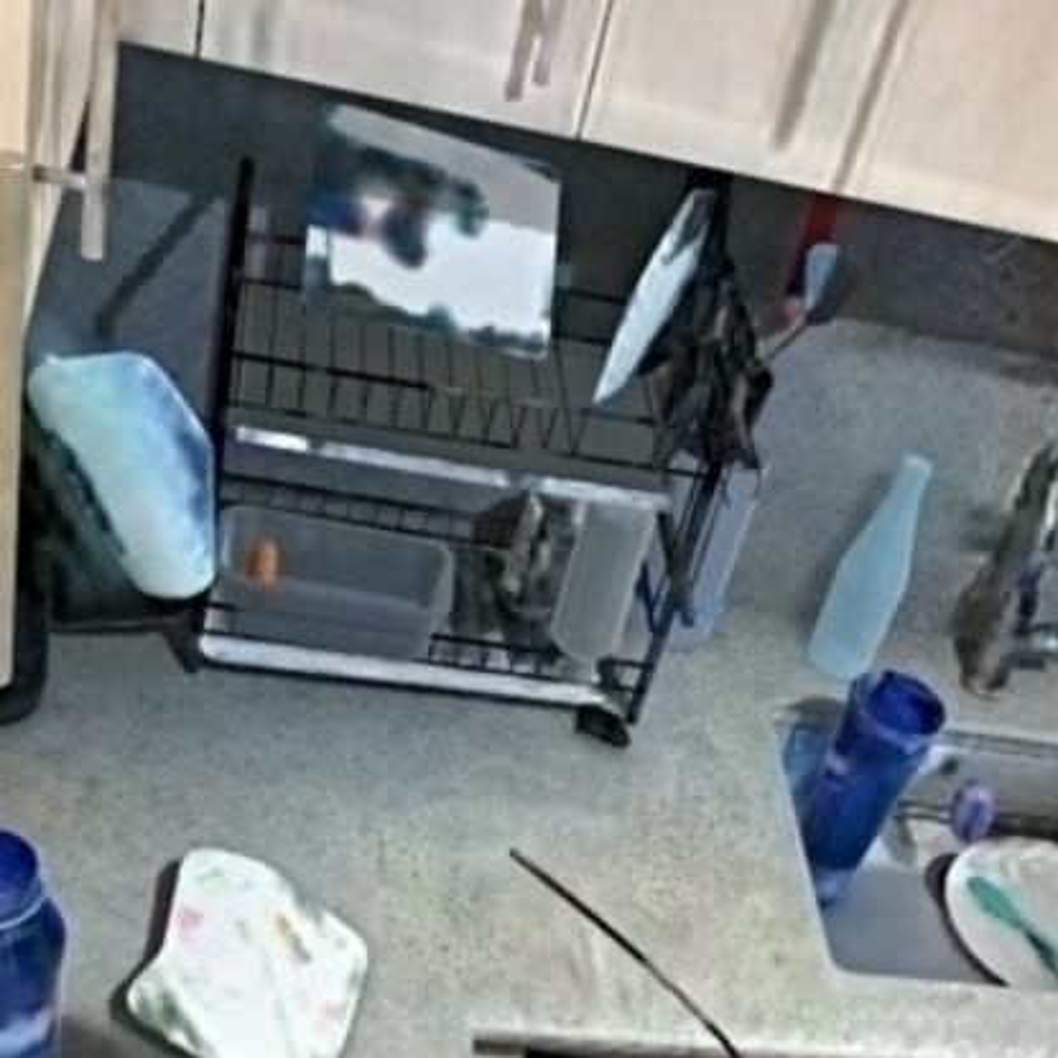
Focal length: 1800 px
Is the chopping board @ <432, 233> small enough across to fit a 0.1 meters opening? no
